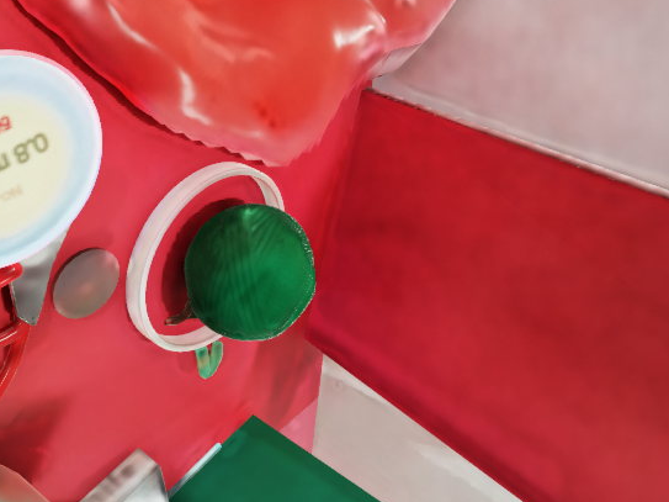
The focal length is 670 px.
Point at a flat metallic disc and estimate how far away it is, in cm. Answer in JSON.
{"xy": [86, 274], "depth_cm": 23.6}
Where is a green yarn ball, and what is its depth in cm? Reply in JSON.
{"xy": [248, 280], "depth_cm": 25.1}
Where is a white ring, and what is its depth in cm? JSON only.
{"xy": [174, 205], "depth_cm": 25.2}
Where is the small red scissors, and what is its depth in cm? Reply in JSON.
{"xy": [32, 280], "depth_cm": 21.2}
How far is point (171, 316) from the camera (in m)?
0.285
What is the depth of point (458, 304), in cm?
31.3
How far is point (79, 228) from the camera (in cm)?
23.0
